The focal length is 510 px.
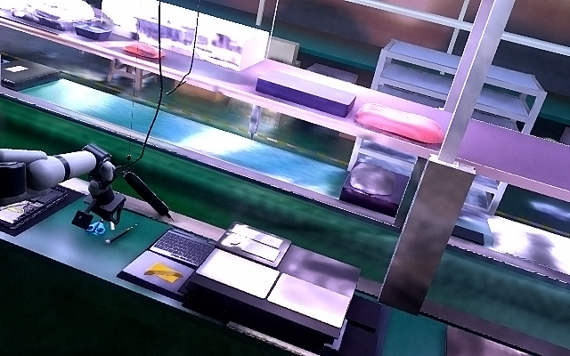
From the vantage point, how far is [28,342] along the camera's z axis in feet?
6.878

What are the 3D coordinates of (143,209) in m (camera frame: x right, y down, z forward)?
(-0.469, 0.105, 1.710)

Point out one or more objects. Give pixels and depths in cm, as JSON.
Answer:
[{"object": "laptop keyboard deck", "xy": [179, 240], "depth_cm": 157.9}, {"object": "white carton", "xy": [228, 51], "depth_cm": 165.1}]

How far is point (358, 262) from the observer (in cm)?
173.6

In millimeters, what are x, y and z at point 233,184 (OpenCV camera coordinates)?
(-205, 27, 2058)

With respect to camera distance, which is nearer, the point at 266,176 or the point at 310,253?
the point at 310,253

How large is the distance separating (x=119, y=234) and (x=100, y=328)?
0.897 m

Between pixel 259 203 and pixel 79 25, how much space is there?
87.1cm

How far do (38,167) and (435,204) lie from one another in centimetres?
96.6

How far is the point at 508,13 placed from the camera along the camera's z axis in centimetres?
117.6

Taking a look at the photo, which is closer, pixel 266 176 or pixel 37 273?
pixel 266 176

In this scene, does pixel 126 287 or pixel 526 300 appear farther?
pixel 526 300

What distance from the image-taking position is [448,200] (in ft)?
4.446

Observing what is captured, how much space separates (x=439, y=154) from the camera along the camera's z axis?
53.10 inches

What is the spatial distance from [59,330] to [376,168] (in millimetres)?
1527

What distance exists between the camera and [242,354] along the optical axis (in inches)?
89.41

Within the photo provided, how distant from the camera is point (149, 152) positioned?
7.095 feet

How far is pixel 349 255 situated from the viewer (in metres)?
1.760
